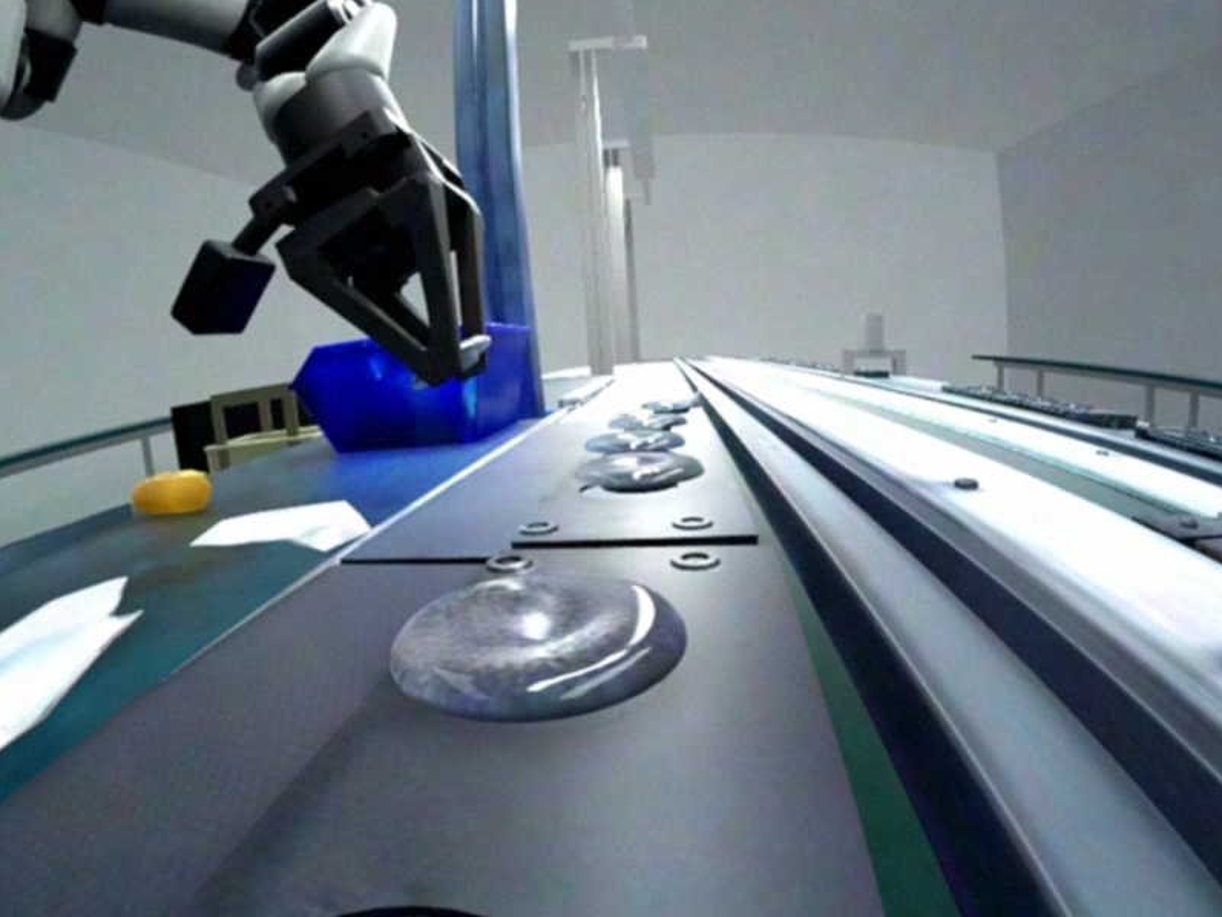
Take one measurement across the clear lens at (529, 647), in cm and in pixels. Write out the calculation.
Real size ≈ 3.6 cm
Opposite edges: (391, 662), (686, 632)
Apparent size = √((686 − 391)² + (662 − 632)²) = 297 px
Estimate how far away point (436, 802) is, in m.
0.055
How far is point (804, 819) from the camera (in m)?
0.050
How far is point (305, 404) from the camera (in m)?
0.426
